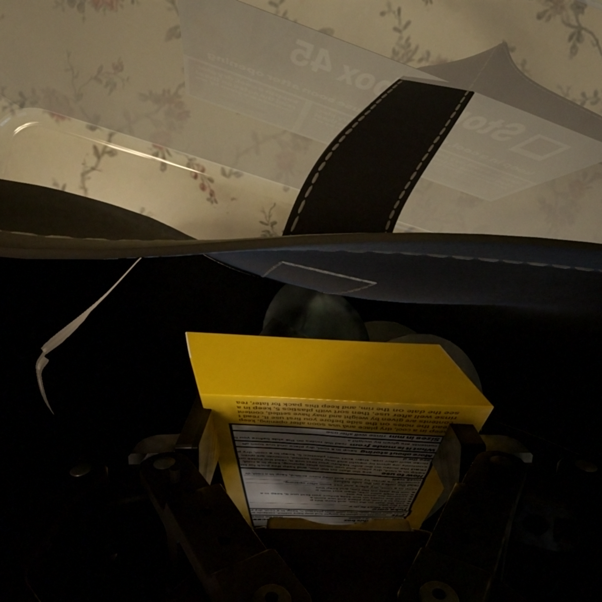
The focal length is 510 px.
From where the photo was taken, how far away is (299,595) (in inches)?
3.16

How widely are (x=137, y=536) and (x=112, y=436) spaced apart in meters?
0.276

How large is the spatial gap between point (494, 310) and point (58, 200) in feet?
0.663

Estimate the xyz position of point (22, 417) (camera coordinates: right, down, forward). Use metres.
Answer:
(-0.177, 0.074, 0.323)

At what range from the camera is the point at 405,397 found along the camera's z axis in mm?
143

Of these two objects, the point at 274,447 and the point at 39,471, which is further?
the point at 39,471

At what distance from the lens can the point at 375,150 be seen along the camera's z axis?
5.85 inches

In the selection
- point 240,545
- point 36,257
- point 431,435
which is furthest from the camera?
point 431,435

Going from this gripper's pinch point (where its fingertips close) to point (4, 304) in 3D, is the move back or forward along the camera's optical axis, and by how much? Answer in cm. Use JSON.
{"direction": "forward", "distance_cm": 10.2}

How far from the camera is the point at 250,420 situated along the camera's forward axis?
15.7 cm

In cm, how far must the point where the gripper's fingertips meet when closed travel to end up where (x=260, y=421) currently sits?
3.1

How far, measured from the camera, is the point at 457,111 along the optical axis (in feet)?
0.552

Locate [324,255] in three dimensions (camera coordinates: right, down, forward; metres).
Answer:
(0.005, -0.009, 0.100)

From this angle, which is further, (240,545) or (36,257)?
(240,545)

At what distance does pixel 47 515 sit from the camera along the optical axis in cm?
10.4

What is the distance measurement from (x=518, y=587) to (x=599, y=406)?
0.154 metres

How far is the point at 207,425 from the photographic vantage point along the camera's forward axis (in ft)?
0.486

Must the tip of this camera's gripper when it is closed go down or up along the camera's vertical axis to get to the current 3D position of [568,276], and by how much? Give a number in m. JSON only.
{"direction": "up", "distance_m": 0.042}

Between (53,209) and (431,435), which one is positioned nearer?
(53,209)

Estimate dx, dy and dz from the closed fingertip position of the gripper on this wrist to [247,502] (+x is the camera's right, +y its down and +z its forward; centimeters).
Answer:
(-2.9, 4.1, 1.5)

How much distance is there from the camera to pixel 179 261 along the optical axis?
0.367 metres

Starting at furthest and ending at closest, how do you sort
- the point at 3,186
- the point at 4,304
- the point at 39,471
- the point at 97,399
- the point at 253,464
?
the point at 97,399 > the point at 39,471 > the point at 4,304 > the point at 253,464 > the point at 3,186

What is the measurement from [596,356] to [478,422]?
0.105 meters

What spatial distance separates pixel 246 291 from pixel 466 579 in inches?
12.00

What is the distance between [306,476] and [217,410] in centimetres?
4.7

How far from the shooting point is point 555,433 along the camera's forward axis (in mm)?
293

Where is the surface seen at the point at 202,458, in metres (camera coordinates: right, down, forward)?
(-0.028, 0.044, 0.142)
